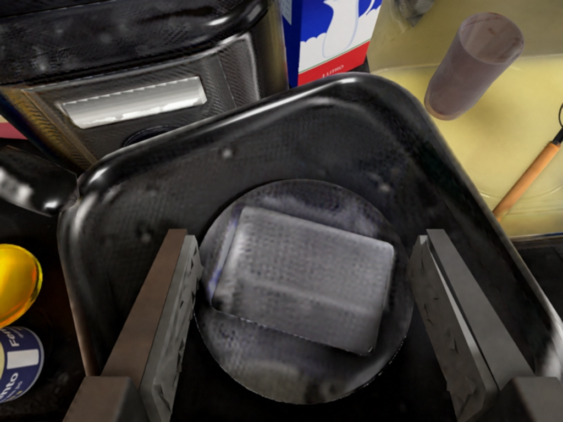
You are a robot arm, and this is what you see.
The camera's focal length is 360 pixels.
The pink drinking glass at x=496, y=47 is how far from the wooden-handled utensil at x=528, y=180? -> 17.1cm
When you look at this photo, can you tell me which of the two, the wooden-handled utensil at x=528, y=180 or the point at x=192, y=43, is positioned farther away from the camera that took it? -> The wooden-handled utensil at x=528, y=180
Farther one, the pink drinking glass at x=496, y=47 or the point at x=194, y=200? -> The pink drinking glass at x=496, y=47
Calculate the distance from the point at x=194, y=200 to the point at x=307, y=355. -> 5.8cm
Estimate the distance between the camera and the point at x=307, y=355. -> 9.4cm
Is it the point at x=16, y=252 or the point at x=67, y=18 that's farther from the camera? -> The point at x=16, y=252
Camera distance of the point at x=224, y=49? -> 15.8cm
